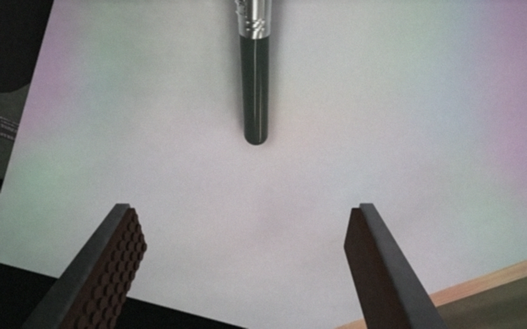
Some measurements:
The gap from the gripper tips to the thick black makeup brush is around 9.1 cm.
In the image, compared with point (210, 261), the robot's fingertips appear higher.
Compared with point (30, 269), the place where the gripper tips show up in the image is higher.
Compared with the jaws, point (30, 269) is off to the left.
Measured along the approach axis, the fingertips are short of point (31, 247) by 13.6 cm.
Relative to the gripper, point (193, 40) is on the left.
